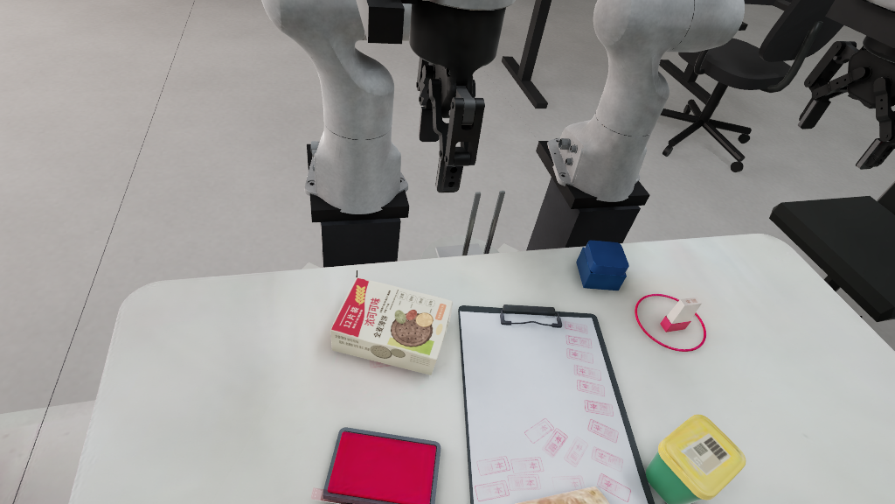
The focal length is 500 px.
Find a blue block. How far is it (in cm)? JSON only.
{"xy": [592, 268], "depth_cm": 81.6}
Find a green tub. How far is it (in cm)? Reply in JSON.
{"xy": [677, 493], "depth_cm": 57.6}
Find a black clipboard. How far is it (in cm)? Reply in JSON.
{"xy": [626, 422], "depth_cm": 67.0}
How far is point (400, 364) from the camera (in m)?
0.680
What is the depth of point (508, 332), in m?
0.749
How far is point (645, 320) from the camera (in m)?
0.809
